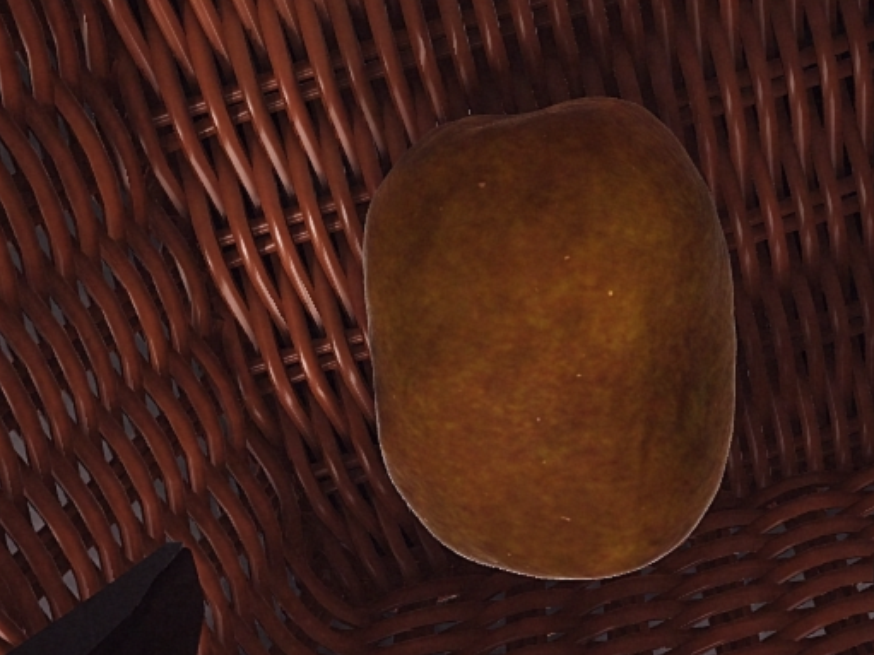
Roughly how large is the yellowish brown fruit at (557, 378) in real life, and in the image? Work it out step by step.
True span ≈ 6.6 cm
Edge pixels: (532, 111), (576, 579)
Span in pixels = sqrt((576 - 532)^2 + (579 - 111)^2) = 470 px
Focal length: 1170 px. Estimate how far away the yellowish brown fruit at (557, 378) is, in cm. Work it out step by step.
Distance from the camera = focal length * true span / span in pixels = 1170 * 6.6 / 470 = 16.4 cm
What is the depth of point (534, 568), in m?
0.17
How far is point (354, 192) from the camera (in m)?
0.19
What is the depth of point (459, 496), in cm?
16.5
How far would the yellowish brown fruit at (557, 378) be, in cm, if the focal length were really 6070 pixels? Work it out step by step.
Distance from the camera = focal length * true span / span in pixels = 6070 * 6.6 / 470 = 85.2 cm
